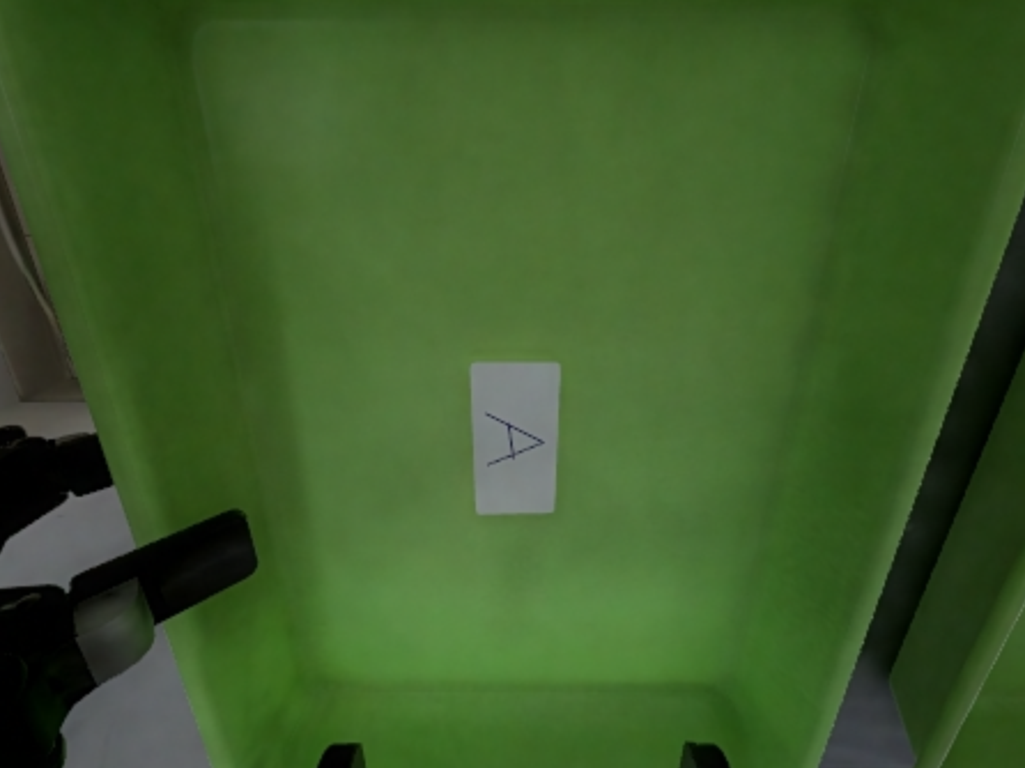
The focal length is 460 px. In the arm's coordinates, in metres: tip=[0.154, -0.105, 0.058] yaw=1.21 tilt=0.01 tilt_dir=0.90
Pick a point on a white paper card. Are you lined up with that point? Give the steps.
White paper card: pixel (513, 447)
Where the gripper would land: (516, 444)
Gap right in the picture ≈ -0.002 m
Gap up in the picture ≈ -0.002 m
Picture right, in the arm's axes = (cos(yaw), sin(yaw)) = (cos(1.21), sin(1.21)) = (0.353, 0.936)
Picture up, in the arm's axes = (-sin(yaw), cos(yaw)) = (-0.936, 0.353)
Move = gap right × picture right + gap up × picture up = -0.002 × (0.353, 0.936) + (-0.002) × (-0.936, 0.353) = (0.001, -0.003) m
New position = tip + move = (0.154, -0.105) + (0.001, -0.003) = (0.155, -0.108) m
Distance to move = √(0.001² + (-0.003)²) = 0.003 m
Lined up (within 0.02 m)? 0.003 < 0.02, so yes
